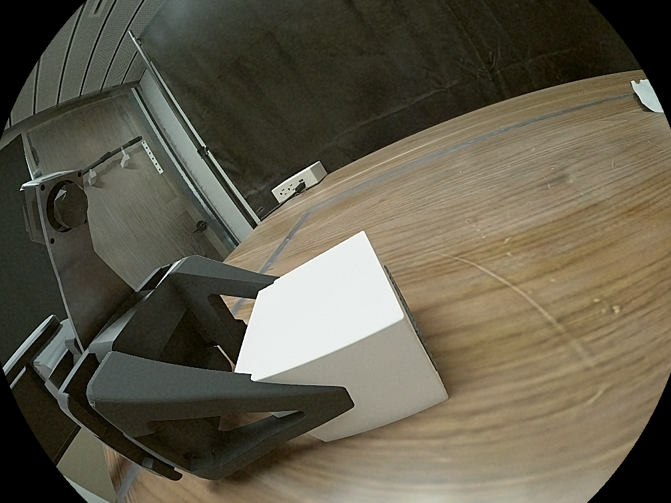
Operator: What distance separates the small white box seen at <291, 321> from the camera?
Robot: 6.9 centimeters
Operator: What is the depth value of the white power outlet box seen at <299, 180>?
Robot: 59.7 centimeters
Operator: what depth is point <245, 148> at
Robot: 64.4 centimeters
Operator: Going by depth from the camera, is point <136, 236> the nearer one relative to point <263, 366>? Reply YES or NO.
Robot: NO
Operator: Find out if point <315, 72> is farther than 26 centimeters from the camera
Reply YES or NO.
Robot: YES
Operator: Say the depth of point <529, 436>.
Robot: 4.1 centimeters
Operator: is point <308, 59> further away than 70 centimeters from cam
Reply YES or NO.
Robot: NO
